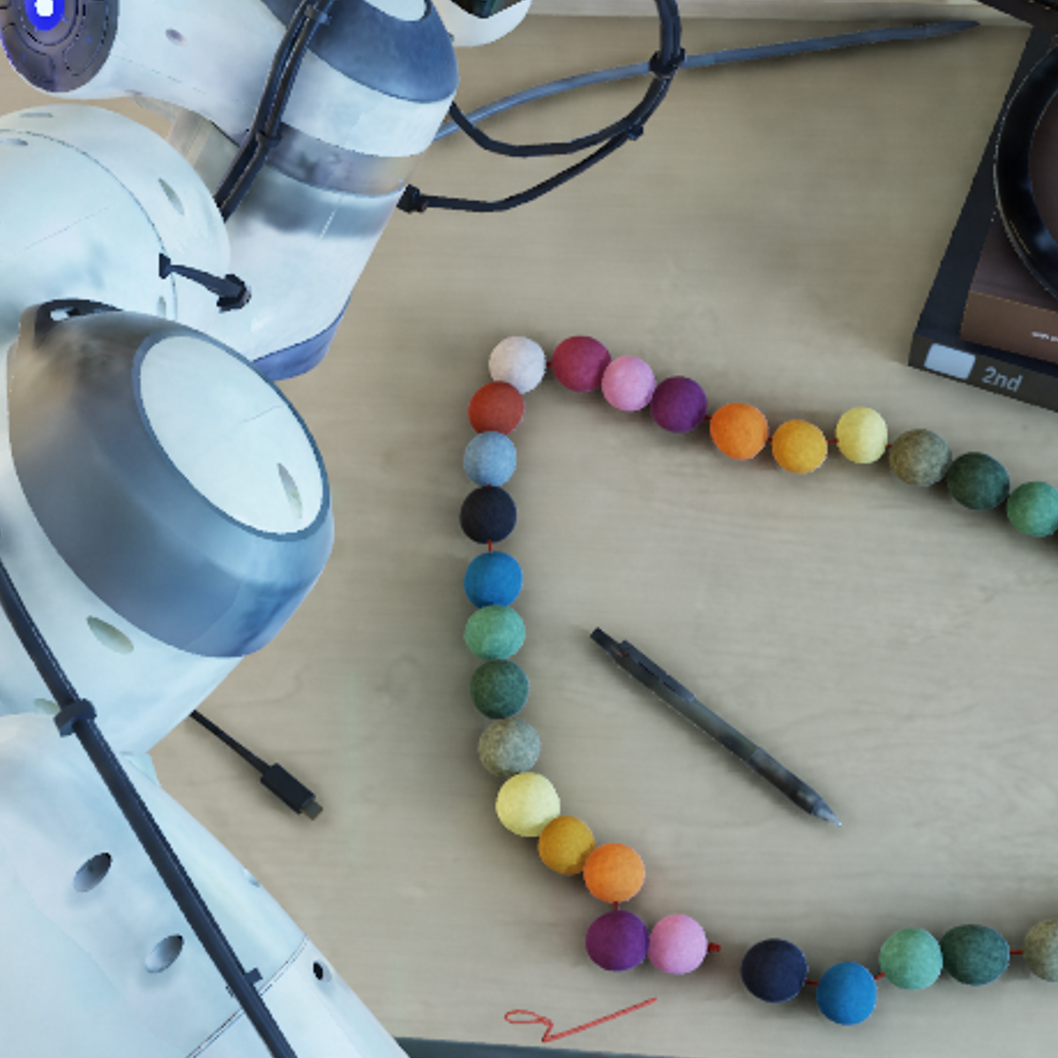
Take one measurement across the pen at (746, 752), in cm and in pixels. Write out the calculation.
Actual size ≈ 14.3 cm
Edges: (594, 631), (840, 826)
Size in the image = √((840 − 594)² + (826 − 631)²) = 314 px
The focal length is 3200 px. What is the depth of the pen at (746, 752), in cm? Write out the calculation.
Depth = focal length × actual size / size in the image = 3200 × 14.3 / 314 = 145.7 cm
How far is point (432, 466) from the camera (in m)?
1.538
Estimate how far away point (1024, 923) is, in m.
1.398
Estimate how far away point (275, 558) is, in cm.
89.4
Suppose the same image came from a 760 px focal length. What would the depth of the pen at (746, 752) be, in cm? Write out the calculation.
Depth = focal length × actual size / size in the image = 760 × 14.3 / 314 = 34.6 cm
